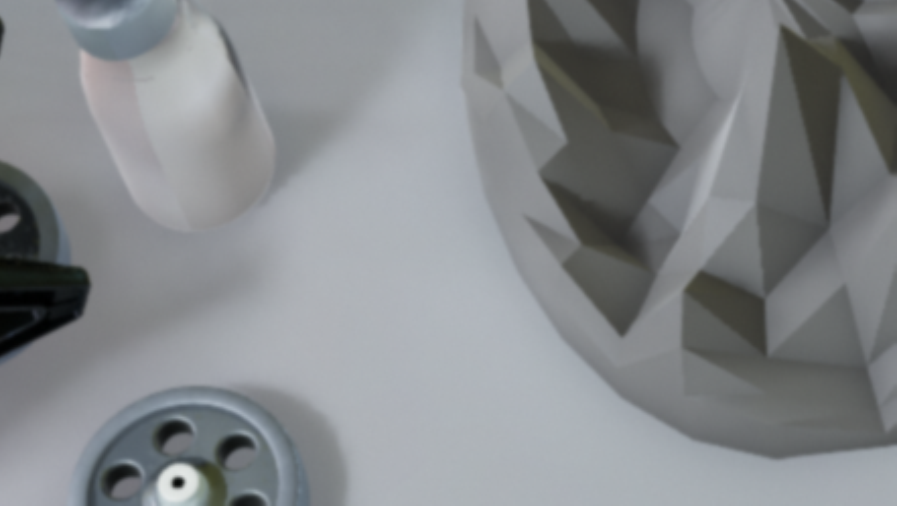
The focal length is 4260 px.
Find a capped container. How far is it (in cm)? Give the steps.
Pixel: (183, 57)
Edge pixels: (91, 110), (235, 49)
Span in pixels = √((235 − 91)² + (110 − 49)²) = 156 px
Real span ≈ 3.6 cm
Depth = focal length × real span ÷ span in pixels = 4260 × 3.6 ÷ 156 = 98.3 cm
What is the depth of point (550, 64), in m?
0.98
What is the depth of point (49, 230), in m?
1.01
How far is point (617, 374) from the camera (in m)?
0.96
